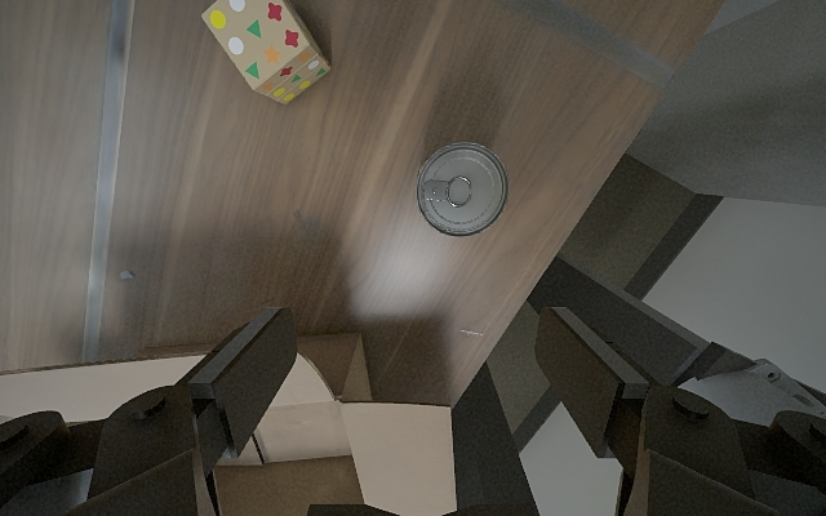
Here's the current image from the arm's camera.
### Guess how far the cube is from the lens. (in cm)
Roughly 21 centimeters.

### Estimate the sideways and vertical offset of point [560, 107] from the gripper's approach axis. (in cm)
14 centimeters right, 11 centimeters up.

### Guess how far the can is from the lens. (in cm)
Roughly 20 centimeters.

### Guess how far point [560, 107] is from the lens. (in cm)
Roughly 27 centimeters.

